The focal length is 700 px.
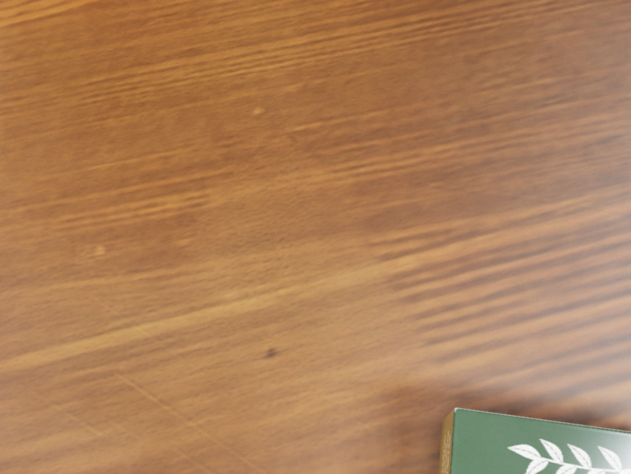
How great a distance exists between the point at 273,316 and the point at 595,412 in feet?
0.305

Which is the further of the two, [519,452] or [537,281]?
[537,281]

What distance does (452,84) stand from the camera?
0.760ft

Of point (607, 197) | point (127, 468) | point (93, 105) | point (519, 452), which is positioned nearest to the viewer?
point (519, 452)

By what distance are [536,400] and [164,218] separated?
122mm

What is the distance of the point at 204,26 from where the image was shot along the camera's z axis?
0.804 ft

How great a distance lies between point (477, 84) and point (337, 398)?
0.365 ft

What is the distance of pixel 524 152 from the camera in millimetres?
221

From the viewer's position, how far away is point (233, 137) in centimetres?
22.9

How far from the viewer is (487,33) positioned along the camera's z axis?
238mm

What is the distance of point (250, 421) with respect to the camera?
0.196 metres

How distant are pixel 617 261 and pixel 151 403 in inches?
5.56

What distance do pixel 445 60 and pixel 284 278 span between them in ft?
0.302

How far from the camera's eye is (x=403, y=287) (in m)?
0.208

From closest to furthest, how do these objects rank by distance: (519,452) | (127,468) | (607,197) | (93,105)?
1. (519,452)
2. (127,468)
3. (607,197)
4. (93,105)

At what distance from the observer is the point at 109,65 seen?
0.241 meters

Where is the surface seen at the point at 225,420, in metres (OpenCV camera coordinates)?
(-0.025, 0.051, 0.197)

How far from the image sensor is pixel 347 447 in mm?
192

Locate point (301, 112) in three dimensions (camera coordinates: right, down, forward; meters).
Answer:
(-0.005, -0.041, 0.231)

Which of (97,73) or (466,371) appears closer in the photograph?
(466,371)

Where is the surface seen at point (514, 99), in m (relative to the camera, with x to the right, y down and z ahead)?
(0.064, -0.045, 0.228)

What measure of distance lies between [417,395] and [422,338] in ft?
0.053
